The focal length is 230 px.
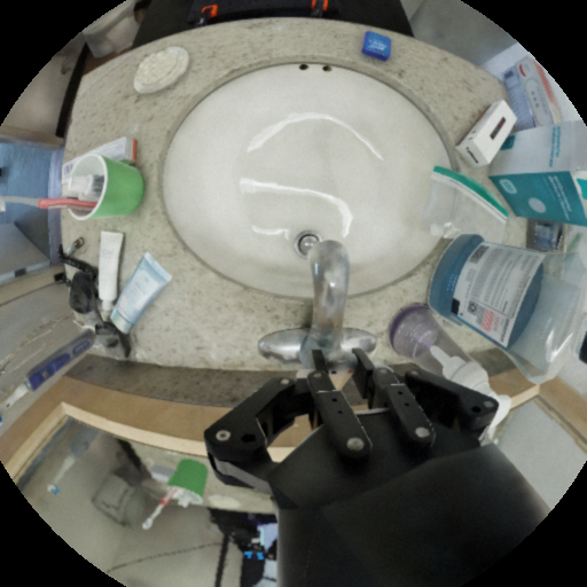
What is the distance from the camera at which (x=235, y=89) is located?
249 mm

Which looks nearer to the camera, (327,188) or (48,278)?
(327,188)

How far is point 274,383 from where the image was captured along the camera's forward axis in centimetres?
11.2

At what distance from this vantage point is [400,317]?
286 mm

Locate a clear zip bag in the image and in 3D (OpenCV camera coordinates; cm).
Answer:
[456, 203], at (22.9, -12.6, 25.2)

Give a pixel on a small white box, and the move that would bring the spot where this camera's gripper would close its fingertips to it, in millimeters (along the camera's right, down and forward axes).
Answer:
[487,141], offset (237, -260, 25)

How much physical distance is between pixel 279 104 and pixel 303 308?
0.334 metres

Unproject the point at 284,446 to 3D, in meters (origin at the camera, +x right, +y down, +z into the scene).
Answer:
(-0.008, 0.148, 0.192)

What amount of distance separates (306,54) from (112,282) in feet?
1.366

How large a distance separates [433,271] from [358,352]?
0.214 m

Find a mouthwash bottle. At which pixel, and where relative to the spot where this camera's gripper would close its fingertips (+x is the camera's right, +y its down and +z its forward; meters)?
(542,329), offset (0.165, -0.022, -0.061)

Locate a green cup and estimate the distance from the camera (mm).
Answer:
(118, 192), 188 mm

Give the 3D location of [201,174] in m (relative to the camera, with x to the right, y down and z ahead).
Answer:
(-0.148, -0.191, 0.321)

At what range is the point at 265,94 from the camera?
27.6 centimetres

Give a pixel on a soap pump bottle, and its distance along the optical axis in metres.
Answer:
[436, 344], 0.221 metres

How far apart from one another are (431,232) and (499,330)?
0.554 ft

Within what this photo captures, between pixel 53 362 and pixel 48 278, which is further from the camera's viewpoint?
pixel 48 278

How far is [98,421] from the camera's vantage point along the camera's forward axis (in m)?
0.183

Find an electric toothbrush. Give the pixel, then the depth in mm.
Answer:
(83, 342), 244 mm

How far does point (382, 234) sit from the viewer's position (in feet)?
1.276

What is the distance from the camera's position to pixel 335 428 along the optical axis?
0.235 feet

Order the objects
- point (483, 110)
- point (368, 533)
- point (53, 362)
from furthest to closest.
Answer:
point (483, 110)
point (53, 362)
point (368, 533)

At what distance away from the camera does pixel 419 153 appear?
0.300 metres
